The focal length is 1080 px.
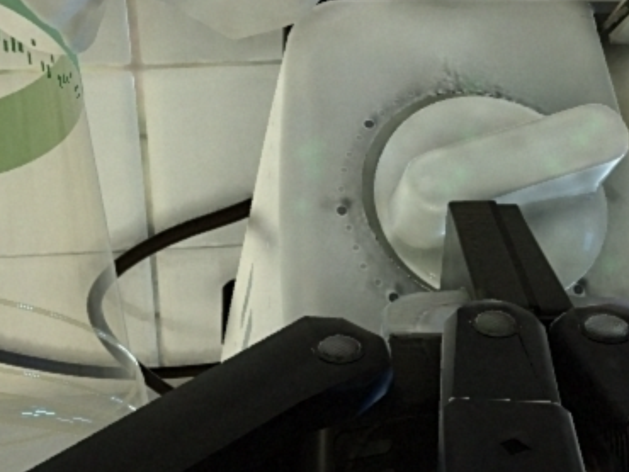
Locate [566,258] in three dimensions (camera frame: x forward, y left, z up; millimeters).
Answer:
(179, -41, -4)

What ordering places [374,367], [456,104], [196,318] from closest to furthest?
[374,367] < [456,104] < [196,318]

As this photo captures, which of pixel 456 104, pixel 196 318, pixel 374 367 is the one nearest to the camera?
pixel 374 367

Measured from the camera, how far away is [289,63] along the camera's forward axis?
19.7 centimetres

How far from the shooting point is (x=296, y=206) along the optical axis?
18.2 centimetres

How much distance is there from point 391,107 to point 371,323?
0.042 m

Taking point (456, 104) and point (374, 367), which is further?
point (456, 104)

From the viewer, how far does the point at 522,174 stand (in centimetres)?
16.8

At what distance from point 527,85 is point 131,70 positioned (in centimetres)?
10.2

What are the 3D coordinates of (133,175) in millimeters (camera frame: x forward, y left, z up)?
(305, 52, 17)

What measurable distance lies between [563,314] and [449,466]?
0.039 m

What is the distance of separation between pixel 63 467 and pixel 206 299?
1.001ft

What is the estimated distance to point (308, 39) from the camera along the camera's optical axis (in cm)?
19.7

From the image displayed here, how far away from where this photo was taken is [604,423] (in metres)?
0.111

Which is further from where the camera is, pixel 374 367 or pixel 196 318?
pixel 196 318

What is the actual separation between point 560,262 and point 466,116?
0.029m

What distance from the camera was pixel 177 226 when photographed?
334 mm

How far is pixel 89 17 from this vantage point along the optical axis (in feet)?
0.548

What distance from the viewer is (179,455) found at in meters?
0.100

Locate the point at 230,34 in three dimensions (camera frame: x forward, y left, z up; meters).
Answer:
(0.203, 0.016, 0.038)

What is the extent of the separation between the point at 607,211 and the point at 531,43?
1.43 inches

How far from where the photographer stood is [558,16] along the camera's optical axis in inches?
8.16
